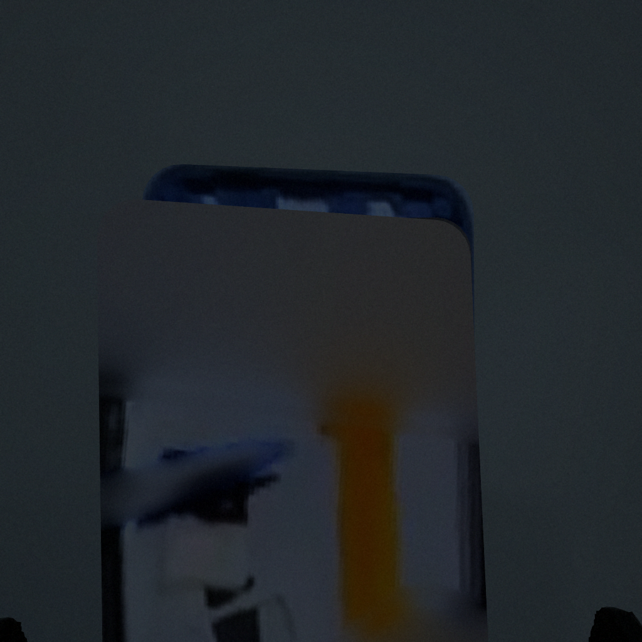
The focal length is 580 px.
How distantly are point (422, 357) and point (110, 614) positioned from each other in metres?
0.084

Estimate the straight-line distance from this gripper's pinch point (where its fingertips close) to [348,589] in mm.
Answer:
28

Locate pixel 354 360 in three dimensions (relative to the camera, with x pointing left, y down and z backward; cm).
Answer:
(-0.7, 0.8, -12.2)

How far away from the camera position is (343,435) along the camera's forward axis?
0.399ft

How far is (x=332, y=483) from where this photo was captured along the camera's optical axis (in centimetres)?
12.1

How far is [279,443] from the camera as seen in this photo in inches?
4.78

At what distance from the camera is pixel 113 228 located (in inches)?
4.84

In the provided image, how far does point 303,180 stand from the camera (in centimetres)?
13.7

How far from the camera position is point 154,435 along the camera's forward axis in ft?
0.397

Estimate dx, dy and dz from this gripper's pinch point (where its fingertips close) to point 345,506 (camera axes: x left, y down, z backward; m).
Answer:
(-0.006, -0.013, -0.028)

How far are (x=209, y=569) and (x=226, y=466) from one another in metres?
0.021

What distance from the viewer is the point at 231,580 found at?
0.120 m

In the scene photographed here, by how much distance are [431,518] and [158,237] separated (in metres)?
0.083

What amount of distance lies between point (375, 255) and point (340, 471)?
0.152ft

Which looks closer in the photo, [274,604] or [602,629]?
[602,629]

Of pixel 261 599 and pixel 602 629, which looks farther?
pixel 261 599

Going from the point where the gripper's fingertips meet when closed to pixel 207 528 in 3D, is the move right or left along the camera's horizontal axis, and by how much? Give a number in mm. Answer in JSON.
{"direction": "left", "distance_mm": 22}

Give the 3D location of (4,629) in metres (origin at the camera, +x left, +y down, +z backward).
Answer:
(0.047, 0.046, -0.086)

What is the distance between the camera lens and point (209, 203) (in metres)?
0.137

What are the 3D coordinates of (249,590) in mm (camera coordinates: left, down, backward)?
(15, 56, -120)

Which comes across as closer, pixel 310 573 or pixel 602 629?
pixel 602 629

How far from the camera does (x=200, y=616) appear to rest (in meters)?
0.119

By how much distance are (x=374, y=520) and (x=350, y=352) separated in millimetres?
36

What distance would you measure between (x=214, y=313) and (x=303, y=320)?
0.019 metres
